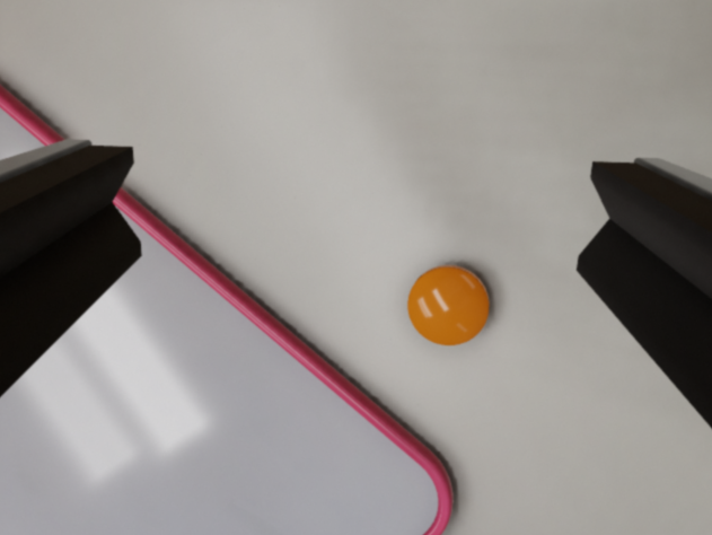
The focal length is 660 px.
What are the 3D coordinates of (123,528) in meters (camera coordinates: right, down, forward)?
(-0.103, 0.116, 0.295)

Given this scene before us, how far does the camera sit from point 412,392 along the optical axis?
26.2 centimetres

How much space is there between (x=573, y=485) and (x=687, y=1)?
0.177 m

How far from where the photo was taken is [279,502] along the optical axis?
0.276 m

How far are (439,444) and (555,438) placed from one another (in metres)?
0.045

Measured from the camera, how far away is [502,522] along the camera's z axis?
265 mm

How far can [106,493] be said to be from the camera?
293 mm

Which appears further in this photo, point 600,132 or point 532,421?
point 532,421

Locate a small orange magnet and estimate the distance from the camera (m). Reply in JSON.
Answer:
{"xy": [450, 317], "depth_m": 0.241}

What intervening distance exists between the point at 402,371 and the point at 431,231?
2.24 inches

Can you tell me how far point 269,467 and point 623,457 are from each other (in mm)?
139

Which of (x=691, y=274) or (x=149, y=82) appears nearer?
(x=691, y=274)

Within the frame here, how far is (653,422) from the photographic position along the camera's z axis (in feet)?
0.804

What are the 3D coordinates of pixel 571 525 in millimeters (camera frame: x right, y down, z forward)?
(84, 101, 259)

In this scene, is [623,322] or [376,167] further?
[376,167]

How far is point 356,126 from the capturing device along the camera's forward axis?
247 millimetres

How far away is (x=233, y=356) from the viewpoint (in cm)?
26.7

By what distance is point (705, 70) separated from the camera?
219mm
